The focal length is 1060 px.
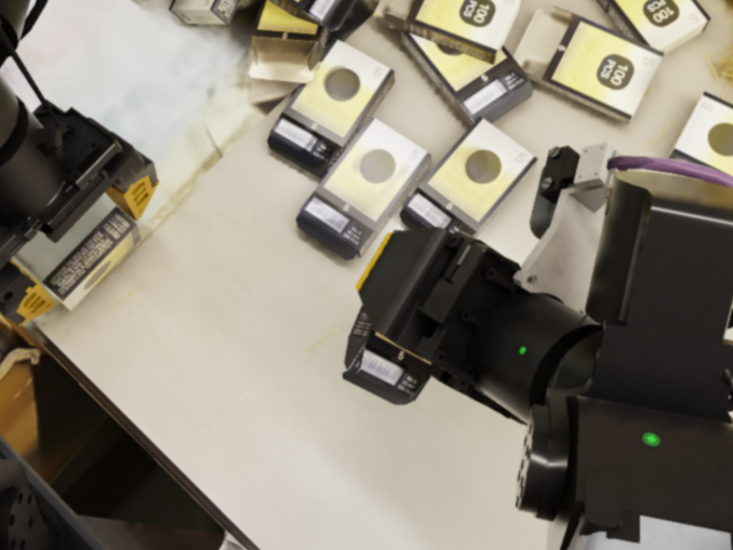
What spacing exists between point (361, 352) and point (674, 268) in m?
0.215

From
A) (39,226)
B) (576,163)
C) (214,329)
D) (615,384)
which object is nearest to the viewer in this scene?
(615,384)

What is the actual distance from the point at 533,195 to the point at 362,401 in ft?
0.599

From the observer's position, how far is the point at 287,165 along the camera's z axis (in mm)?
734

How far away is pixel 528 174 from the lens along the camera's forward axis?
71.6 centimetres

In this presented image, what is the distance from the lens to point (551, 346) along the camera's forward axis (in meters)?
0.460

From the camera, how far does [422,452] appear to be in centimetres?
67.9

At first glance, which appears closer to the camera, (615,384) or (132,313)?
(615,384)

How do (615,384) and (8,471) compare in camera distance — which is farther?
(8,471)

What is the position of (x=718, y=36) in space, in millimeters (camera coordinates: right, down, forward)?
(248, -168, 745)

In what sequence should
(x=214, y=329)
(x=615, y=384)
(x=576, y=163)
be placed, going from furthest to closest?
(x=214, y=329) → (x=576, y=163) → (x=615, y=384)

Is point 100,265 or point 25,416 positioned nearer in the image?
point 100,265

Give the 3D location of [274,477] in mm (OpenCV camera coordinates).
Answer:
(-60, 130, 679)

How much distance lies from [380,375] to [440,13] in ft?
0.916

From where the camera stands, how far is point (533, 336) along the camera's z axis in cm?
47.0

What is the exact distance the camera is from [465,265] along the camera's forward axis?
0.488 m

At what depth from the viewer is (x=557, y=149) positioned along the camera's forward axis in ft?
1.693

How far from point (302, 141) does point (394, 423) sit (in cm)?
20.1

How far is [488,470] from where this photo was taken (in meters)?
0.674

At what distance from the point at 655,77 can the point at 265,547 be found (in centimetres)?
41.5

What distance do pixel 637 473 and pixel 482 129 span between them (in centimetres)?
40.5

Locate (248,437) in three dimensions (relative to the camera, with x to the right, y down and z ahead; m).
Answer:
(-0.077, 0.106, 0.686)

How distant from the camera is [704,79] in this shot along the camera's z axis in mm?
737
